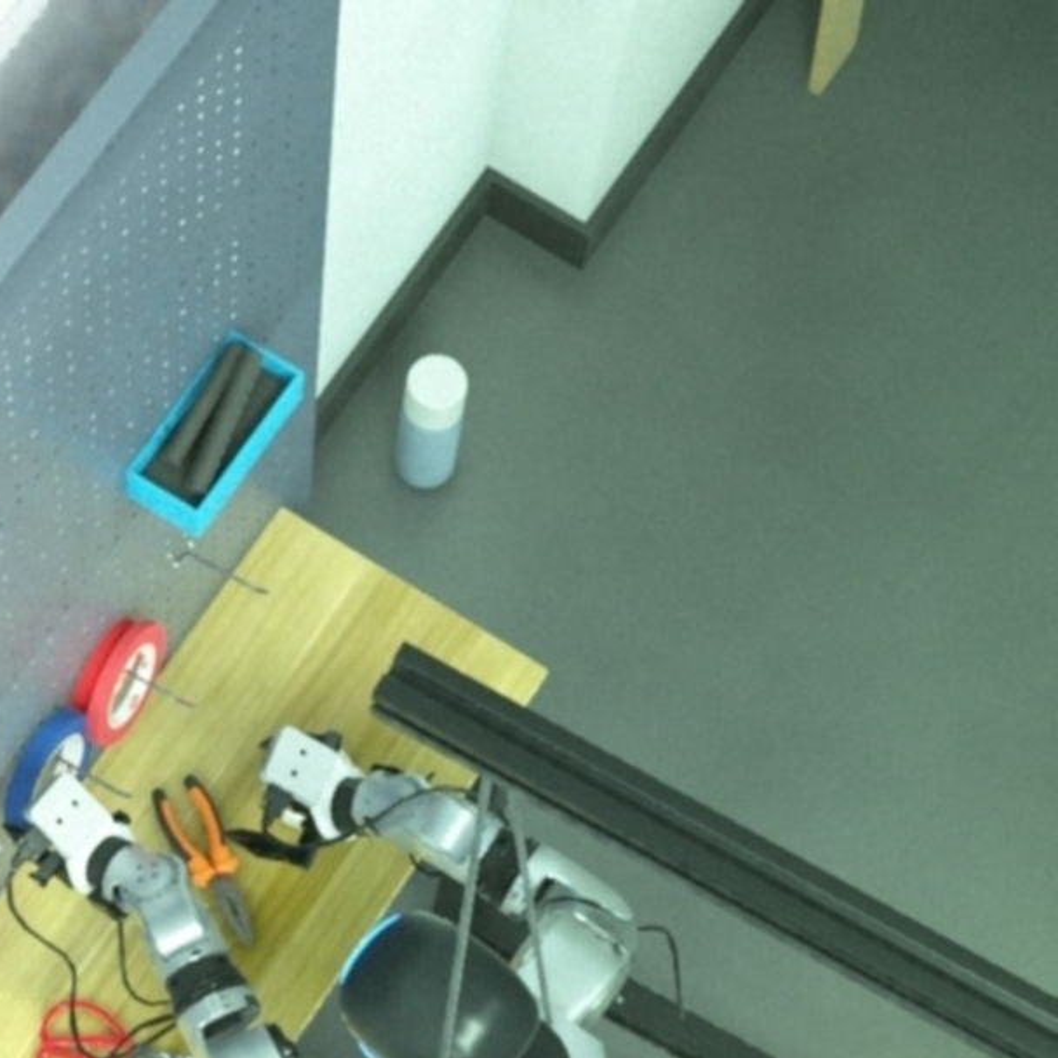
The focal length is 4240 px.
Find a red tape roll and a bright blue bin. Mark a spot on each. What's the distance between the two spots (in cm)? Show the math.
Red tape roll: at (140, 639), depth ~ 356.3 cm
Bright blue bin: at (185, 517), depth ~ 334.8 cm
Offset in the image plane ~ 10.6 cm
Depth offset = 356.3 - 334.8 = 21.5 cm
Straight-line distance = sqrt(offset in the image plane**2 + depth offset**2) = sqrt(10.6**2 + 21.5**2) = 24.0 cm
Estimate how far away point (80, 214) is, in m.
2.90
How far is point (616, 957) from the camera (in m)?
3.29
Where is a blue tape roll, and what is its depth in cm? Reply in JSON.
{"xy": [79, 743], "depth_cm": 357.7}
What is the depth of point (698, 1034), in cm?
423.9
